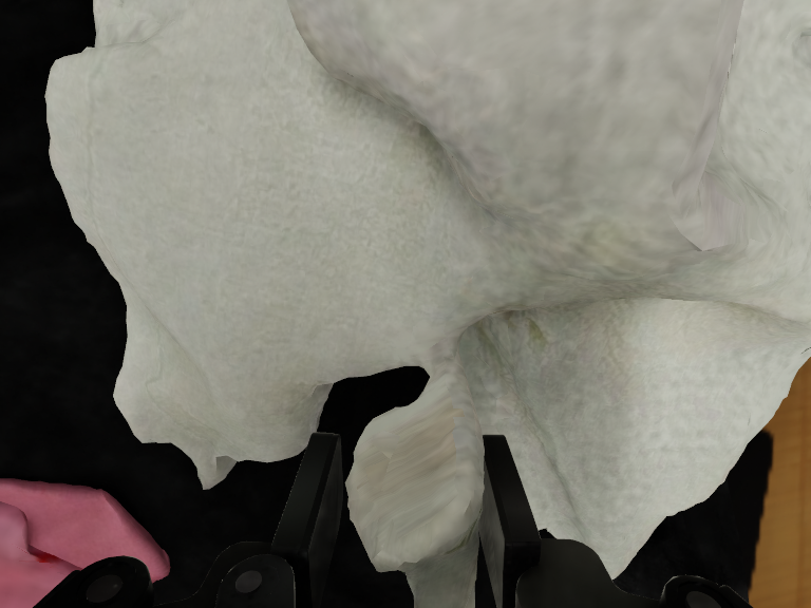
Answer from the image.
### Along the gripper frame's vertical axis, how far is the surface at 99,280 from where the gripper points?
Up 3.6 centimeters

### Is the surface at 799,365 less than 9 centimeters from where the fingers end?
No

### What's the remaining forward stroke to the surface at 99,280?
3.9 centimeters

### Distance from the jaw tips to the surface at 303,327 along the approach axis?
0.9 centimeters

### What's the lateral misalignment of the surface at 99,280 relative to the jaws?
Left 9.6 centimeters

